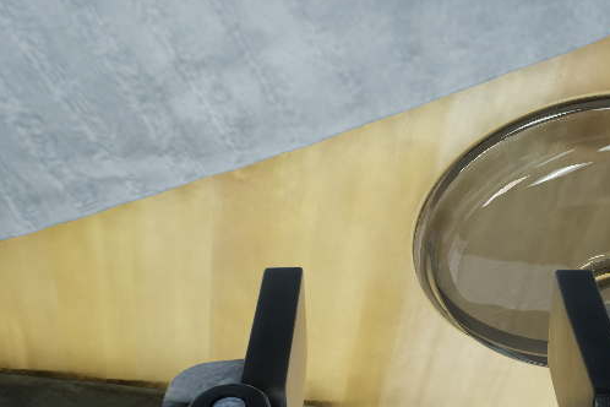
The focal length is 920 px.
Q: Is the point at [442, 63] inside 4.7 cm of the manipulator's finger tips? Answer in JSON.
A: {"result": false}
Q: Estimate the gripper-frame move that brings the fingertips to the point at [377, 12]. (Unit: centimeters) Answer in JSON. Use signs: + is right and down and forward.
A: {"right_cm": -1.1, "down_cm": -3.6, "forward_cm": 8.1}
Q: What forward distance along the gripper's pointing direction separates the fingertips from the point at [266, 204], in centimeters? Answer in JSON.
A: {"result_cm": 11.0}
